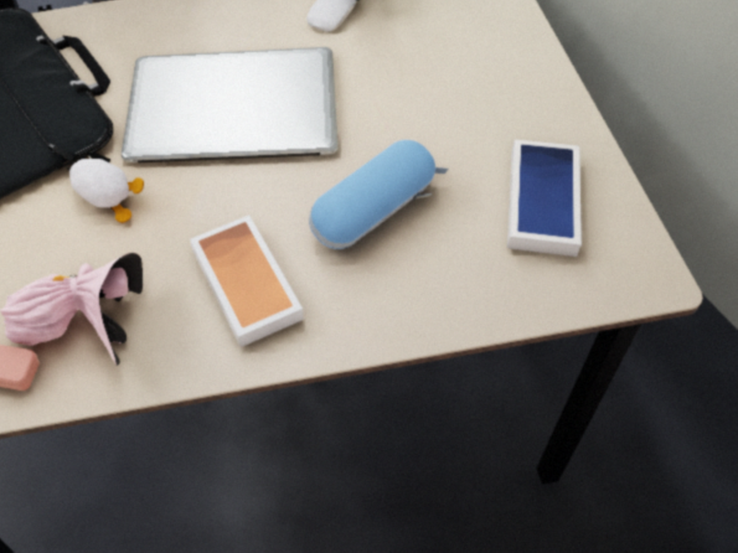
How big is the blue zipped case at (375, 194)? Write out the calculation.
True size ≈ 19.9 cm
Edge pixels: (316, 238), (431, 154)
Size in pixels = √((431 − 316)² + (238 − 154)²) = 142 px
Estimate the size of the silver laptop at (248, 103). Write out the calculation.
True size ≈ 32.3 cm
Edge pixels: (127, 109), (336, 100)
Size in pixels = √((336 − 127)² + (109 − 100)²) = 209 px
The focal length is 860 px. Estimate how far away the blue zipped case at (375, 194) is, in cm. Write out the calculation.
Distance = focal length × true size / size in pixels = 860 × 19.9 / 142 = 120.5 cm
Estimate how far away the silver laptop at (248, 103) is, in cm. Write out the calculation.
Distance = focal length × true size / size in pixels = 860 × 32.3 / 209 = 132.9 cm
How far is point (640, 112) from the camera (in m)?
1.442
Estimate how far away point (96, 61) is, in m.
1.429
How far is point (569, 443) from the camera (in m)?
1.537
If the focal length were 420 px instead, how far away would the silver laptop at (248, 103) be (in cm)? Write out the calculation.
Distance = focal length × true size / size in pixels = 420 × 32.3 / 209 = 64.9 cm
